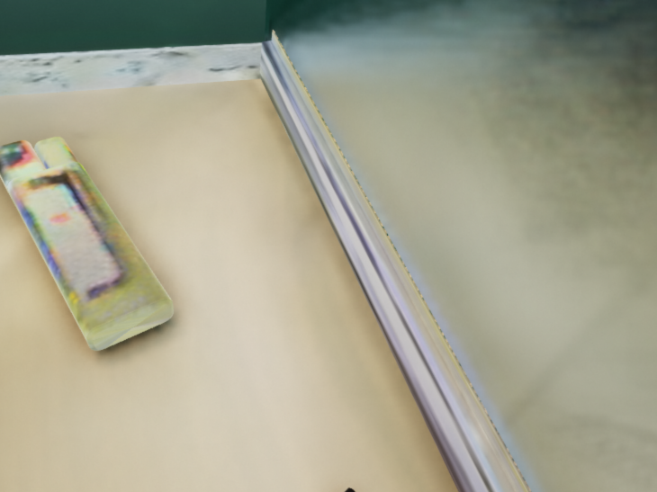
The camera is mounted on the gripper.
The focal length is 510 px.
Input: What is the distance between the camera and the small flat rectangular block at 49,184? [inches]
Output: 6.6 inches.
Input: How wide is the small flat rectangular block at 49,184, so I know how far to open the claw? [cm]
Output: 2.5 centimetres or so.
